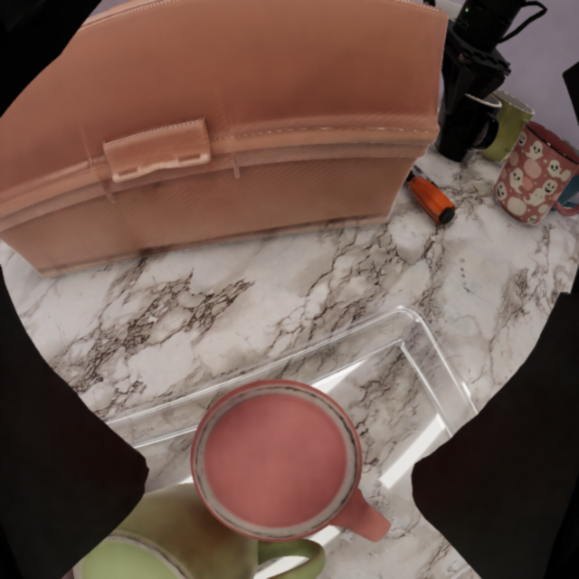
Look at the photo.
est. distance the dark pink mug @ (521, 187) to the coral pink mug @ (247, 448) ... 15.3 inches
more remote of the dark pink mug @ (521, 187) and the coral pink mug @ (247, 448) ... The dark pink mug
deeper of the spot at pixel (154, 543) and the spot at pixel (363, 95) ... The spot at pixel (363, 95)
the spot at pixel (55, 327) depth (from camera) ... 8.6 inches
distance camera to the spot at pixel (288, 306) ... 9.3 inches
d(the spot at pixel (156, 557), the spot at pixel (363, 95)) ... 10.1 inches
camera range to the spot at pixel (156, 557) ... 2.5 inches
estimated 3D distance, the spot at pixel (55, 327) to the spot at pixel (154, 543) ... 9.5 inches
